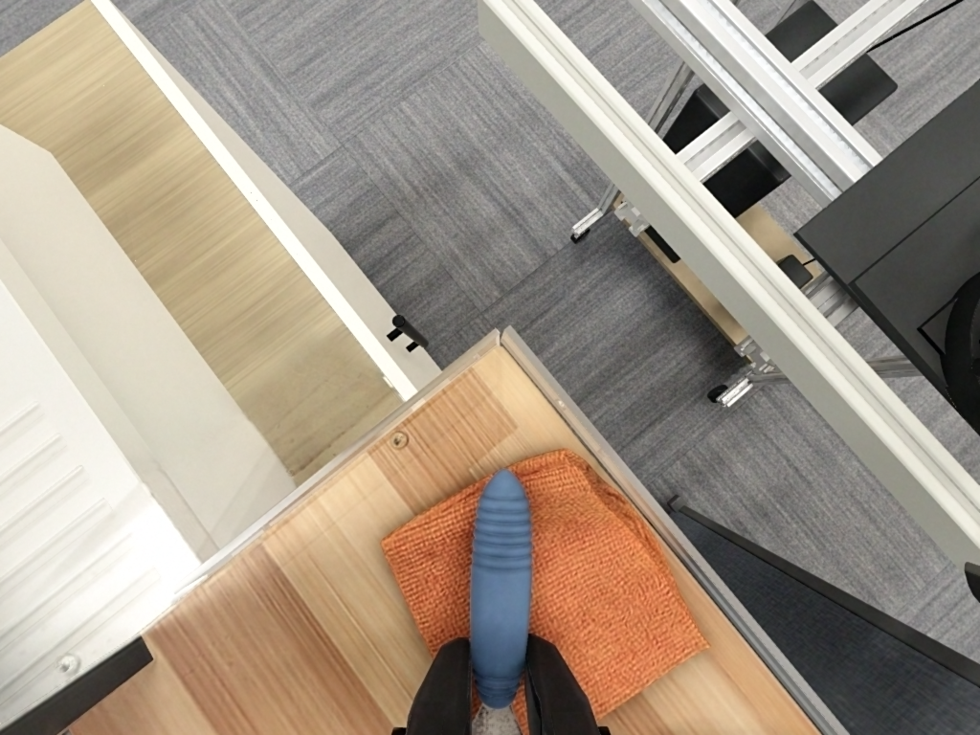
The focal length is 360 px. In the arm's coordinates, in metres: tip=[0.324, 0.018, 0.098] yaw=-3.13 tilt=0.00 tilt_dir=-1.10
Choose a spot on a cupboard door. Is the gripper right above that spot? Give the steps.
Cupboard door: pixel (391, 340)
Spot straight below the gripper: (497, 653)
Offset right in the picture ≈ -0.100 m
Offset up in the picture ≈ 0.162 m
Picture right, in the arm's axes = (cos(yaw), sin(yaw)) = (cos(-3.13), sin(-3.13)) = (-1.000, -0.012)
Picture up, in the arm's axes = (-sin(yaw), cos(yaw)) = (0.012, -1.000)
Move = offset right · picture right + offset up · picture up = -0.100 · (-1.000, -0.012) + 0.162 · (0.012, -1.000) = (0.102, -0.161) m
New position = tip + move = (0.324, 0.018) + (0.102, -0.161) = (0.426, -0.143) m
Length of the move = √(0.102² + (-0.161)²) = 0.191 m
Lined up (within 0.02 m)? 0.191 ≥ 0.02, so no
